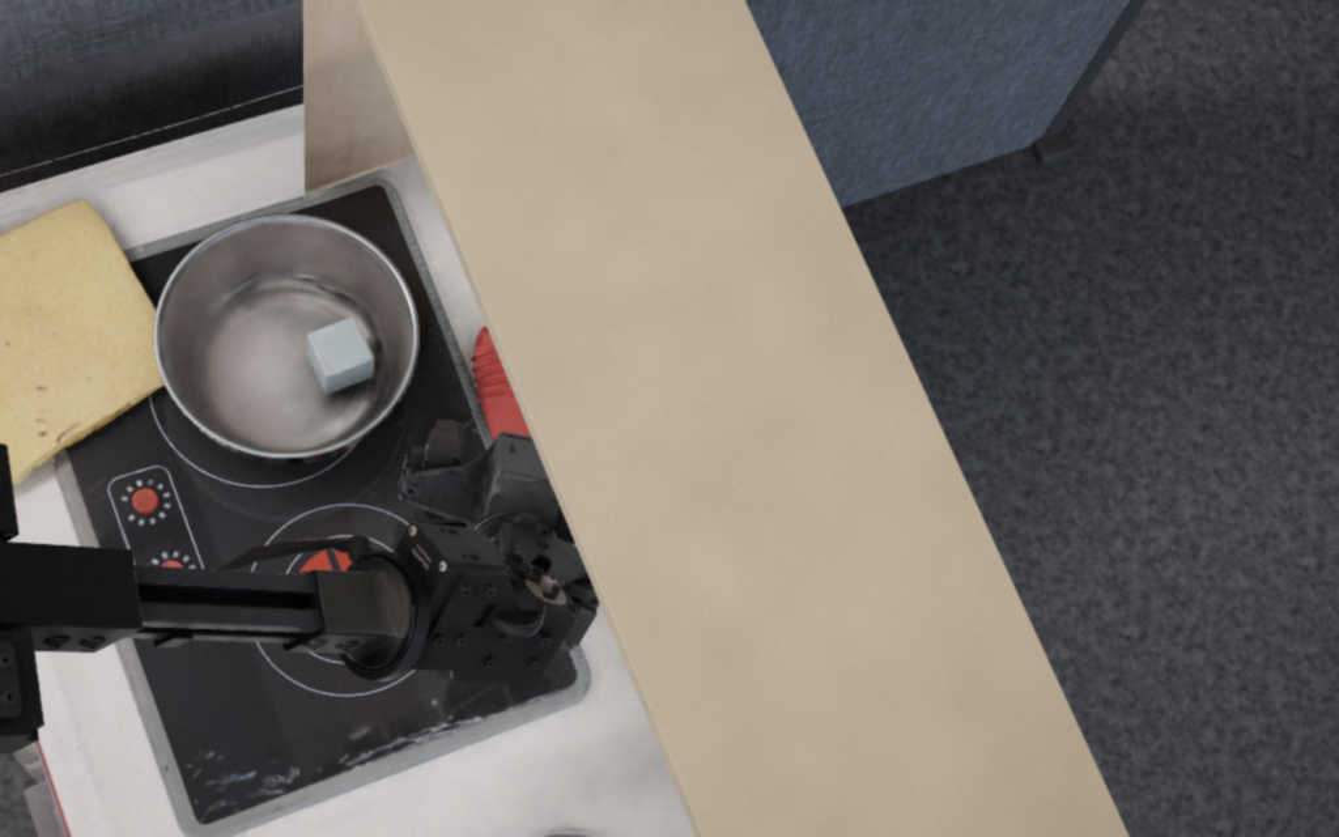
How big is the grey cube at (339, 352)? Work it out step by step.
True size: about 3.1 cm
Edge pixels: (328, 325), (352, 384)
Size in the image = sqrt((352 - 328)^2 + (384 - 325)^2) = 64 px
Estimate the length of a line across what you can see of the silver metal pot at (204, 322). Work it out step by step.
True size: about 11.9 cm
Edge pixels: (196, 426), (377, 245)
Size in the image = sqrt((377 - 196)^2 + (426 - 245)^2) = 256 px
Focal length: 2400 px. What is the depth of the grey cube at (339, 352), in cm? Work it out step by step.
Depth = focal length * true size / size in the image = 2400 * 3.1 / 64 = 116.2 cm
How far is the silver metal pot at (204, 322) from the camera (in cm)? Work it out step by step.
Depth = focal length * true size / size in the image = 2400 * 11.9 / 256 = 111.6 cm
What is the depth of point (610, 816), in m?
1.088
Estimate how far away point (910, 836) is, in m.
0.662
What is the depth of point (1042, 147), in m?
1.948
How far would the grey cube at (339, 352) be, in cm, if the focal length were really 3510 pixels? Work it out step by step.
Depth = focal length * true size / size in the image = 3510 * 3.1 / 64 = 170.0 cm
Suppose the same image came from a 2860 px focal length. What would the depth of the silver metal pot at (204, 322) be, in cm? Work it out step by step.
Depth = focal length * true size / size in the image = 2860 * 11.9 / 256 = 132.9 cm
